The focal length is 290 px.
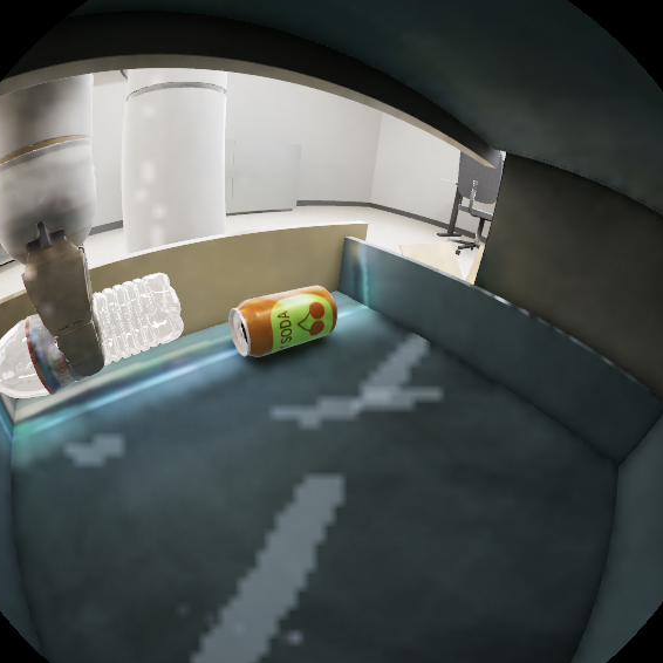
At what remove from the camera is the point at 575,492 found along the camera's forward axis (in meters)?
0.187

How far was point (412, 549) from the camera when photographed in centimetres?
15.6

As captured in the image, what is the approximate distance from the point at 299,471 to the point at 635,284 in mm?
396

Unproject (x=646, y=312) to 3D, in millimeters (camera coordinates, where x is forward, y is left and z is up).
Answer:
(185, -348, 29)

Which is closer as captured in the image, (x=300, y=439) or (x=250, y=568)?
(x=250, y=568)

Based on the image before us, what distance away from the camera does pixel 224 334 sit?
36.0 cm

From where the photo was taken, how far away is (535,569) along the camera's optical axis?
5.08 inches

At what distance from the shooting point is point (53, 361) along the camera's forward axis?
0.464 feet

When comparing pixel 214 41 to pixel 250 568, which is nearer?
pixel 214 41

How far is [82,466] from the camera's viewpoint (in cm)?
16.3

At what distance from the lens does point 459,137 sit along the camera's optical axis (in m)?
0.207

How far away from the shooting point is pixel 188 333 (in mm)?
350

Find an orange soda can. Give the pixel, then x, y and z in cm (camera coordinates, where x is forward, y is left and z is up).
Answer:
[278,330], at (30.1, 5.6, 0.1)

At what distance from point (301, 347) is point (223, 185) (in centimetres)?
27.8

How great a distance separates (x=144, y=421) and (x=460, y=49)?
1.125 feet

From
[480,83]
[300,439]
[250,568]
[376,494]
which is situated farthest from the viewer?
[300,439]

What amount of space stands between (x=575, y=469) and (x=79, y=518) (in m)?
0.468

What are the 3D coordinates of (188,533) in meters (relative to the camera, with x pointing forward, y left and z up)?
(0.147, 0.098, -0.137)
